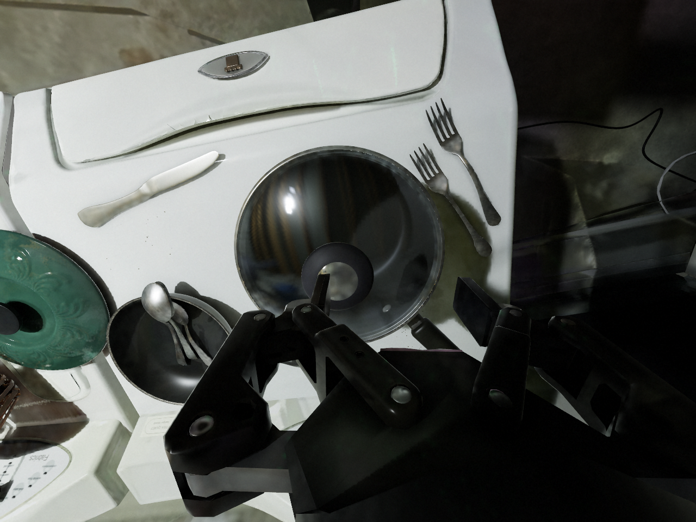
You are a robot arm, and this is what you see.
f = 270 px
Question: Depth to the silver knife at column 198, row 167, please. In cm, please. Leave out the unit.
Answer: 34.2

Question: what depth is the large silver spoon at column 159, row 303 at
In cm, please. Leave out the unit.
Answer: 37.0

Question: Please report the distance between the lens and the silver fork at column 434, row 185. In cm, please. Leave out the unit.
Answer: 34.3

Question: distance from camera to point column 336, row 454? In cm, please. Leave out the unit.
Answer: 6.2

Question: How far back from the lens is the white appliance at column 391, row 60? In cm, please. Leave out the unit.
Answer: 33.2

